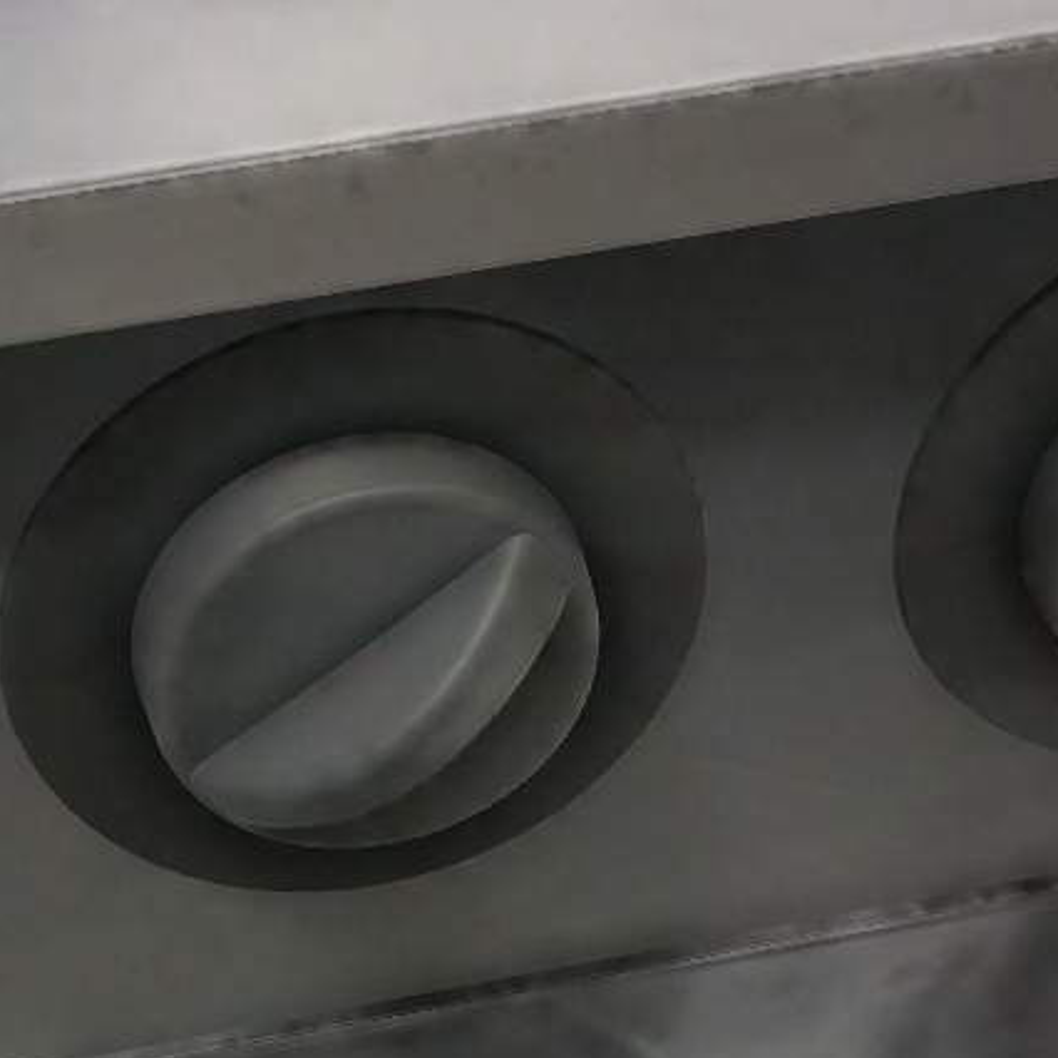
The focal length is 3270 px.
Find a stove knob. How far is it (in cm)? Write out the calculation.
Pixel: (396, 669)
Endpoints: (146, 713), (586, 567)
Size in pixels = sqrt((586 - 146)^2 + (713 - 567)^2) = 464 px
Actual size: about 3.6 cm
Distance = focal length * actual size / size in pixels = 3270 * 3.6 / 464 = 25.4 cm
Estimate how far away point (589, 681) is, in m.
0.26
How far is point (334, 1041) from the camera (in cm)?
29.1
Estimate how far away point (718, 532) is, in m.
0.27
